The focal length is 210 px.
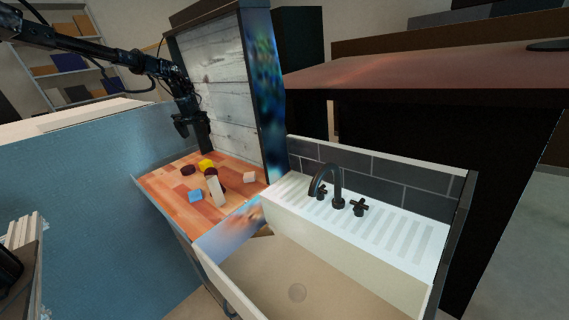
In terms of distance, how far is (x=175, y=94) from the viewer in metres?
0.51

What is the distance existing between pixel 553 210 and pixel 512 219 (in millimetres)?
201

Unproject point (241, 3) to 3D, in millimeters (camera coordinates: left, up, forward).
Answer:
(71, 258, 348)

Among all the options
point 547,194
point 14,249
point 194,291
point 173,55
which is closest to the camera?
point 14,249

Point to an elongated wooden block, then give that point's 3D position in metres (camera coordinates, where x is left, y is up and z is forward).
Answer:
(217, 198), at (0.145, -0.082, 0.455)

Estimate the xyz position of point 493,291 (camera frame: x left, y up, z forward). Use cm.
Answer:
(-70.5, -44.5, 71.3)

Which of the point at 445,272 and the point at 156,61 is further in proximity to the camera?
the point at 156,61

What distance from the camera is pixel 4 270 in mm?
267

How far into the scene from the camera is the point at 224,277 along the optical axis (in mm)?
317

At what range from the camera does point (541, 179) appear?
44.32 inches

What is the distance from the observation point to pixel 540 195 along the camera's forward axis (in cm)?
103.2

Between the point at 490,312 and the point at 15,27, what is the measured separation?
1.24 meters

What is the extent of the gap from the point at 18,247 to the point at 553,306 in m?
1.35

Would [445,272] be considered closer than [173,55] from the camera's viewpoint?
Yes

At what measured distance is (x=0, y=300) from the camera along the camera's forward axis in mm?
256

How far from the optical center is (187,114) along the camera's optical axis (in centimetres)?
53.8

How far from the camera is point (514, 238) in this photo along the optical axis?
2.838 feet

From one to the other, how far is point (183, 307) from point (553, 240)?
1.48 metres
